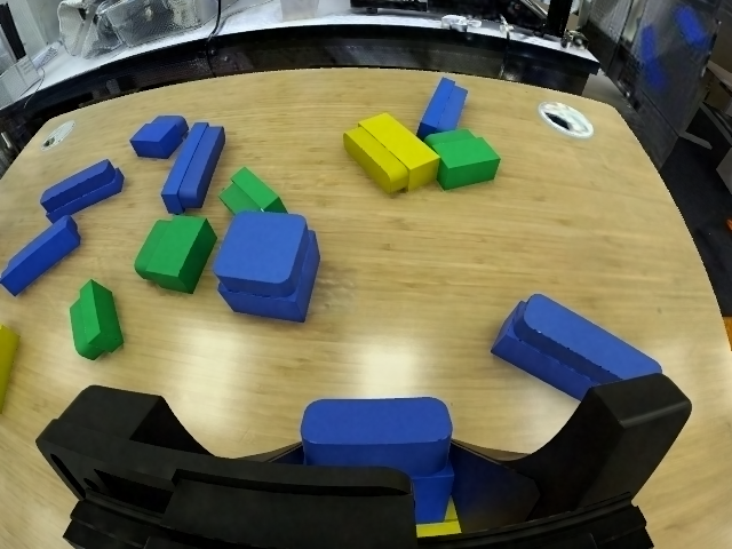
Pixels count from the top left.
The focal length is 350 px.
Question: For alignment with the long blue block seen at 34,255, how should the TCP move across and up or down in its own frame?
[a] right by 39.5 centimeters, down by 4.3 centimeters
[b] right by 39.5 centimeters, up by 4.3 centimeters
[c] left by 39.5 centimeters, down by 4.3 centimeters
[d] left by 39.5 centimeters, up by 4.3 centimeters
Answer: d

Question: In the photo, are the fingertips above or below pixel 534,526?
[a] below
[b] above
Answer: b

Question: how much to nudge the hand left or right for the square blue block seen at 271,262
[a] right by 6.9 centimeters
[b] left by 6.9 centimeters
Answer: b

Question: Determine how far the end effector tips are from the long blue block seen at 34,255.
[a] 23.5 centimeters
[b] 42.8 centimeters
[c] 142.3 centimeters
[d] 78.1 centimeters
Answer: b

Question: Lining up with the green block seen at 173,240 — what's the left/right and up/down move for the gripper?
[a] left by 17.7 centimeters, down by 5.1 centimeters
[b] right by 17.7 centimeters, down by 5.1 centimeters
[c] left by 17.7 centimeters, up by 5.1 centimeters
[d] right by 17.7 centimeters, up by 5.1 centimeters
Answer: c

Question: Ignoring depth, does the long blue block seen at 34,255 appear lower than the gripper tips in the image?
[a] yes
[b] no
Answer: b

